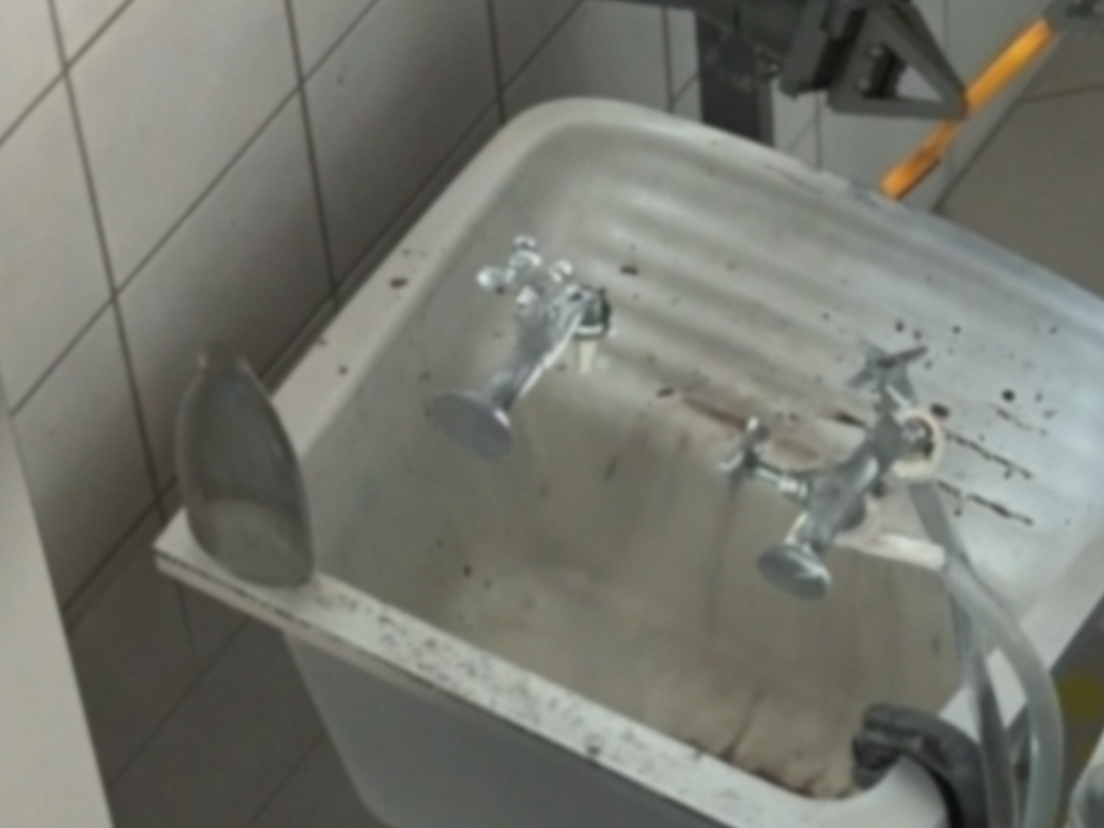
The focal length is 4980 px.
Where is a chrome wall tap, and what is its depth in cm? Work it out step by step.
Location: (476, 412)
Edges: (462, 447), (585, 286)
Apparent size = √((585 − 462)² + (447 − 286)²) = 203 px
Actual size ≈ 11.7 cm
Depth = focal length × actual size ÷ apparent size = 4980 × 11.7 ÷ 203 = 287.0 cm
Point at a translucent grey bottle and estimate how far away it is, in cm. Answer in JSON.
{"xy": [224, 412], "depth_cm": 293.3}
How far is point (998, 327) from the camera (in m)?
3.213
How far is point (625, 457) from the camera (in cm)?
330.0
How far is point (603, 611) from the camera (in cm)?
339.9
